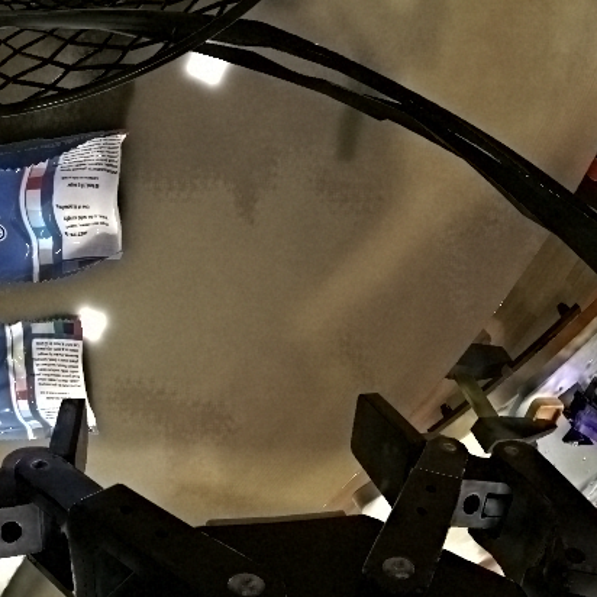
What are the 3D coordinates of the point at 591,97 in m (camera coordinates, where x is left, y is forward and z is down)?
(-0.171, 0.248, -0.106)

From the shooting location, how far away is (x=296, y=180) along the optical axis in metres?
0.22

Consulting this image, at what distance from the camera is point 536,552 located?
102 mm

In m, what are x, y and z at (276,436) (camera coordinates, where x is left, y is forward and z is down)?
(0.011, 0.301, 0.081)

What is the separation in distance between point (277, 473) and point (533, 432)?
10.03 inches

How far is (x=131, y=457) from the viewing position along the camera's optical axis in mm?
280

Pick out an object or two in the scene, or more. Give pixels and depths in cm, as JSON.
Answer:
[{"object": "black wire mesh basket", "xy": [148, 64], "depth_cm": 8.3}, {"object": "blue snack packet", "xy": [22, 362], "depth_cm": 22.2}]

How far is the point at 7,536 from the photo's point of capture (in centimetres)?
9.2

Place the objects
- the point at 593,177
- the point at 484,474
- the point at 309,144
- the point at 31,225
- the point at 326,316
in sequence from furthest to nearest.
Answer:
the point at 593,177
the point at 326,316
the point at 309,144
the point at 31,225
the point at 484,474

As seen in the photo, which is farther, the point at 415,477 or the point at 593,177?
the point at 593,177

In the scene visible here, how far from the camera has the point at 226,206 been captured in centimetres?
22.0

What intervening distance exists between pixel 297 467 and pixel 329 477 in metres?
0.03

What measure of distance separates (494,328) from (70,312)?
5.331 feet

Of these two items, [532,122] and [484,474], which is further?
[532,122]

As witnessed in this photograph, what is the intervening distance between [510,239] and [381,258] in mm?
82

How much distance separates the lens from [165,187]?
0.21m

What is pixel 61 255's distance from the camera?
0.637ft

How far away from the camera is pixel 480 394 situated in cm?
46.8
